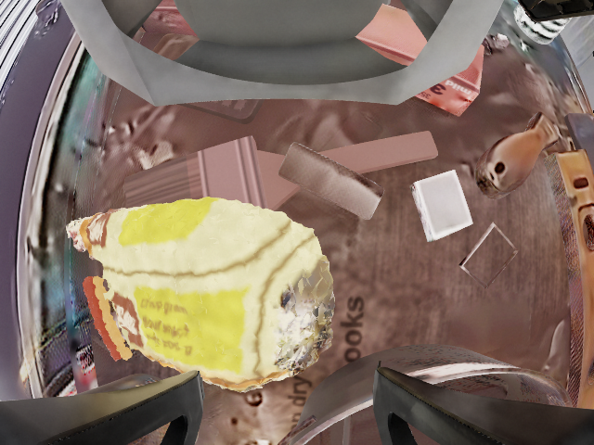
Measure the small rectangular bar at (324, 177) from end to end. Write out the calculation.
Actual size ~ 7.0 cm
Edges: (284, 157), (377, 204)
Size in pixels = sqrt((377 - 284)**2 + (204 - 157)**2) = 104 px
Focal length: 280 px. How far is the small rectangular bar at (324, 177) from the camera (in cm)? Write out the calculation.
Depth = focal length * actual size / size in pixels = 280 * 7.0 / 104 = 18.8 cm
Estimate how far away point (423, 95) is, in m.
0.202
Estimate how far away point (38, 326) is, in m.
0.133
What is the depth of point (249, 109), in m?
0.209
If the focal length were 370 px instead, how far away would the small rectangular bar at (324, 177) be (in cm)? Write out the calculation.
Depth = focal length * actual size / size in pixels = 370 * 7.0 / 104 = 24.9 cm
